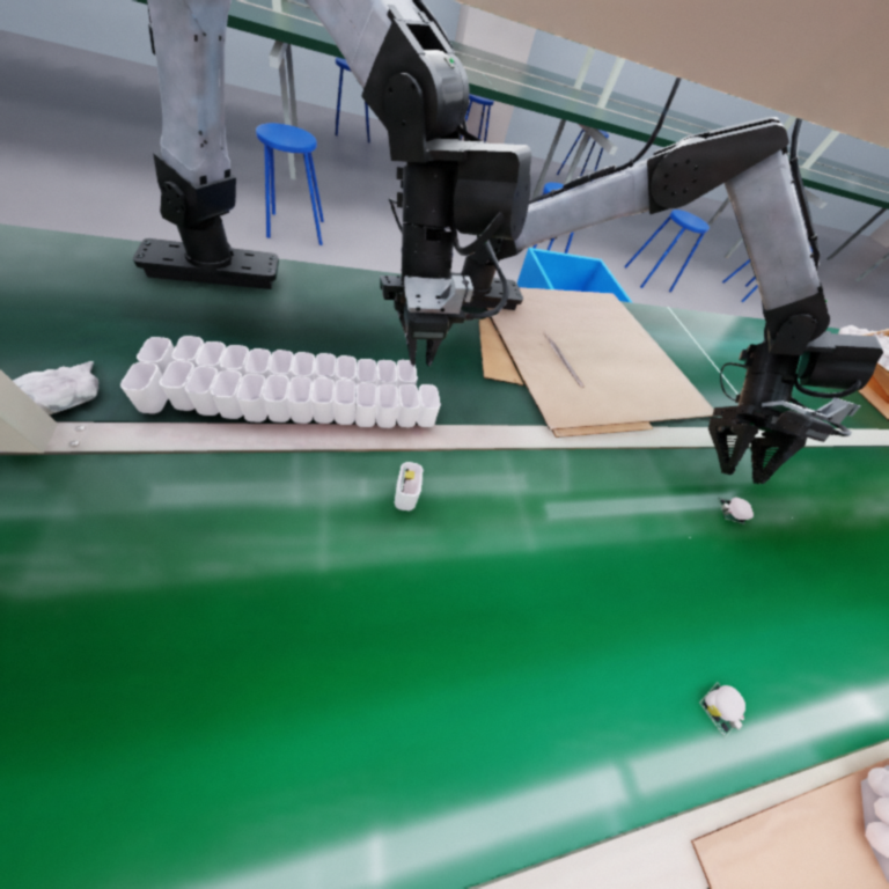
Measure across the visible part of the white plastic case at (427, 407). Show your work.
True span: about 6.0 cm
Opposite edges: (427, 427), (429, 385)
Apparent span = sqrt((429 - 427)^2 + (427 - 385)^2) = 42 px
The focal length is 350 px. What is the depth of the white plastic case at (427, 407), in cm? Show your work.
Depth = focal length * true span / apparent span = 350 * 6.0 / 42 = 50.0 cm
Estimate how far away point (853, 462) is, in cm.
71.4
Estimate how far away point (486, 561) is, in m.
0.427
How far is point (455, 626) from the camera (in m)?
0.379
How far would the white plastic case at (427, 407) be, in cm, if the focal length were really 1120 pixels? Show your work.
Depth = focal length * true span / apparent span = 1120 * 6.0 / 42 = 160.0 cm
